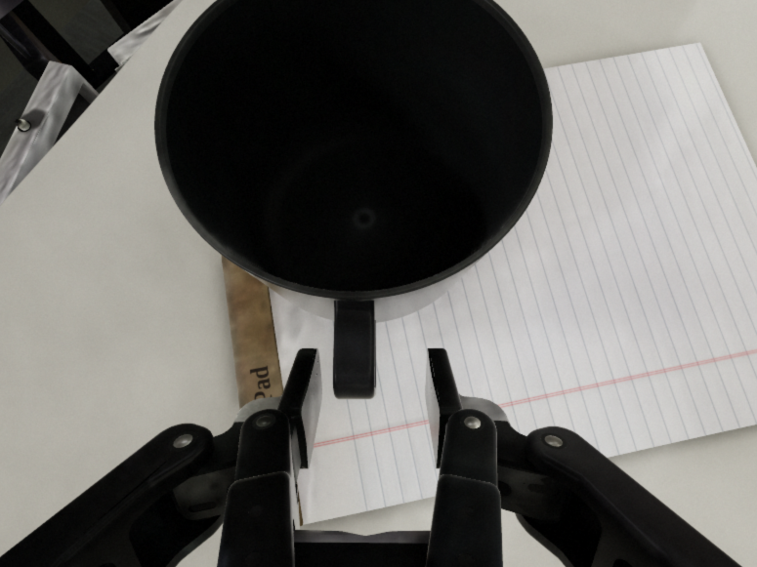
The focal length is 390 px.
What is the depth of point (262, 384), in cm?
19.1
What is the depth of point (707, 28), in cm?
24.4
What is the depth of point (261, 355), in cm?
19.4
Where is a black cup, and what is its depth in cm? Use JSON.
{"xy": [431, 133], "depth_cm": 20.7}
